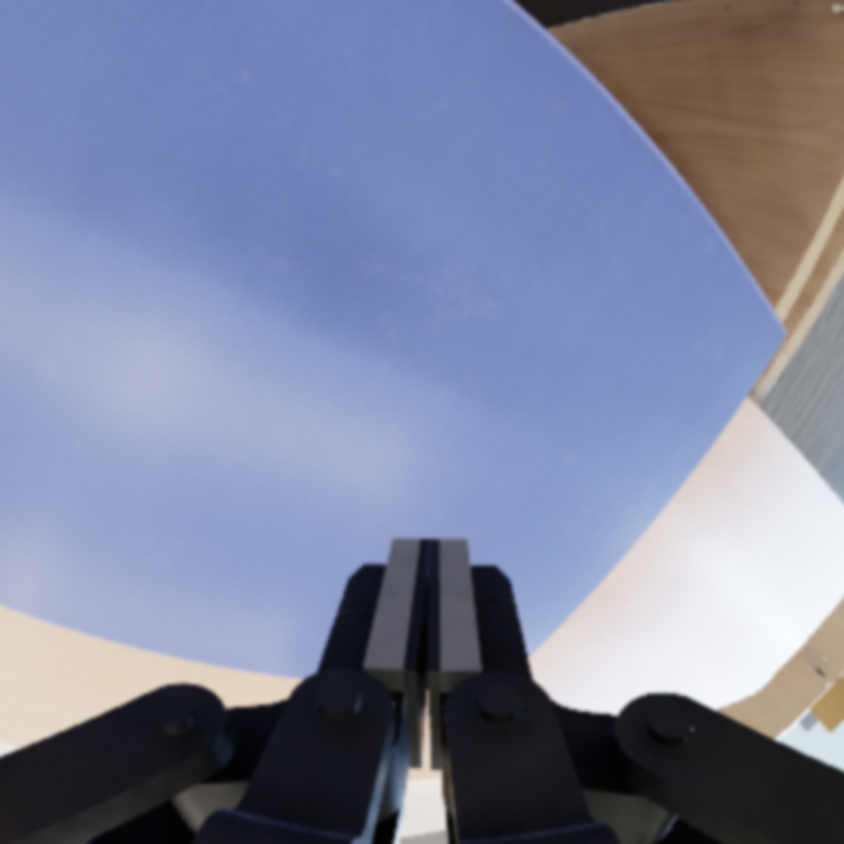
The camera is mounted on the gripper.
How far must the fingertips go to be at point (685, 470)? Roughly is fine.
about 16 cm

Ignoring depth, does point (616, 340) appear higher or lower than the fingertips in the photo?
higher

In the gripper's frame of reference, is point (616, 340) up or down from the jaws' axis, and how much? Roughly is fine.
up: 4 cm

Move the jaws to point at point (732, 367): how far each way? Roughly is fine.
right: 12 cm and up: 2 cm

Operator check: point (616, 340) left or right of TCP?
right

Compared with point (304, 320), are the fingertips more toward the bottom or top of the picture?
bottom

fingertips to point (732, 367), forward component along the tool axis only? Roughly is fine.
about 11 cm

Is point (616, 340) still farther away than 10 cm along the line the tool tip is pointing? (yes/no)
no

